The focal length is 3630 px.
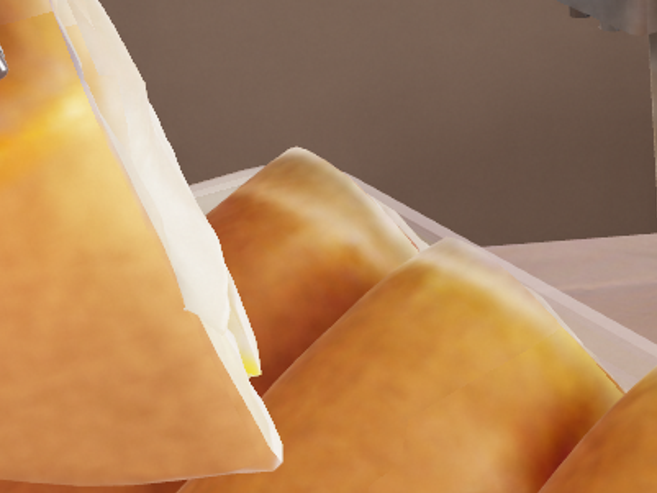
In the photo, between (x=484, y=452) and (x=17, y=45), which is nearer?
(x=17, y=45)

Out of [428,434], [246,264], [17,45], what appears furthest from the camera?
[246,264]

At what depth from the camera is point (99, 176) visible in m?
0.393

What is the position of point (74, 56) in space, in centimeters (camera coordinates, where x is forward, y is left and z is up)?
(39.2, 2.7, 2.1)

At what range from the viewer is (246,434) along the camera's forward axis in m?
0.417

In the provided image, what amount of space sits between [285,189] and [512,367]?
0.217ft

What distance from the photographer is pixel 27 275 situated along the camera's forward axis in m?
0.400

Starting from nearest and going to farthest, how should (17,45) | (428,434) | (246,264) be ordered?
(17,45)
(428,434)
(246,264)

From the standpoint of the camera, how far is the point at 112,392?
0.411m

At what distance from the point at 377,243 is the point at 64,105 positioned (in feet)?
0.584

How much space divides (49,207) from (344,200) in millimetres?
176

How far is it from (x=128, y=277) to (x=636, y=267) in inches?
12.15

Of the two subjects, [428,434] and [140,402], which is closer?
[140,402]

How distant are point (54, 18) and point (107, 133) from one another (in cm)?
1.4

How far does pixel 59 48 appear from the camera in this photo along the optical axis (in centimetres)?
39.1

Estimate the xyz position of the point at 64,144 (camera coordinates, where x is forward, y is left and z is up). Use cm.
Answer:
(39.2, 2.9, 1.1)

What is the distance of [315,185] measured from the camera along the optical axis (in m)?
0.572

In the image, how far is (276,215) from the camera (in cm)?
56.9

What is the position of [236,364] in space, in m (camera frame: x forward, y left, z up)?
(0.421, 0.011, -0.014)

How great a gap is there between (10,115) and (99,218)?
1.5cm

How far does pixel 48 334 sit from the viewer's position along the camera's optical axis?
405mm

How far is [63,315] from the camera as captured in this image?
0.404 metres

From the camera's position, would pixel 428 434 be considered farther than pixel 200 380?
Yes
